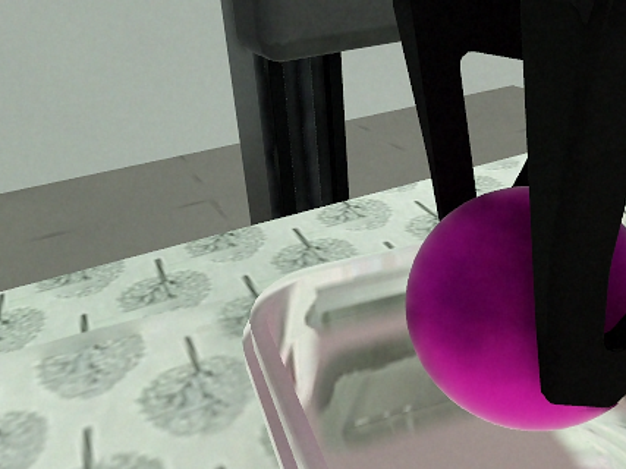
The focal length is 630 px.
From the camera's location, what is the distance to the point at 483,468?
0.222 metres

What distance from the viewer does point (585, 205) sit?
9.3 centimetres

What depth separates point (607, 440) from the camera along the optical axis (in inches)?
8.99

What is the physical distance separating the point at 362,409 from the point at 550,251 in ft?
0.490

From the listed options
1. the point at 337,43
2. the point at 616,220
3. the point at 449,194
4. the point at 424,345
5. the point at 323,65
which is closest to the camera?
the point at 616,220

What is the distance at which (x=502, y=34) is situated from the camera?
15.1cm

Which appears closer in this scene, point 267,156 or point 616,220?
point 616,220

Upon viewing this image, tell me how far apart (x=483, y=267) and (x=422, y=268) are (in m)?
0.017

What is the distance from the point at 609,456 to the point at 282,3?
41.3 cm

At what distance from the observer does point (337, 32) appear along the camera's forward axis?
53.9 centimetres

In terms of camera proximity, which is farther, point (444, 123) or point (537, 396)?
point (444, 123)

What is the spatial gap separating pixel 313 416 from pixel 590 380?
123mm

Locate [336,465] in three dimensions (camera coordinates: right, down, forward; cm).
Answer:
(0.8, 8.3, 22.6)

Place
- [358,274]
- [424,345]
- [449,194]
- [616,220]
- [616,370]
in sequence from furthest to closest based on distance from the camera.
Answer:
1. [358,274]
2. [449,194]
3. [424,345]
4. [616,370]
5. [616,220]

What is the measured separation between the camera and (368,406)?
23.6 cm

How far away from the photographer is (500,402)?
0.128m

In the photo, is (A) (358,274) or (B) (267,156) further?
(B) (267,156)

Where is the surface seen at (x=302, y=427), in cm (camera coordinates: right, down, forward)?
(-0.2, 4.6, 15.0)

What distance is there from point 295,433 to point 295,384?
0.063 meters

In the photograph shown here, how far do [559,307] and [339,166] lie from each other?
0.627 metres

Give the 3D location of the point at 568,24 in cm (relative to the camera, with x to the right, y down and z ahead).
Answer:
(3.2, -2.7, 7.9)

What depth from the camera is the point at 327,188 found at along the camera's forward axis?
2.458 feet

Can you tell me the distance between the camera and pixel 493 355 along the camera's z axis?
0.404 feet
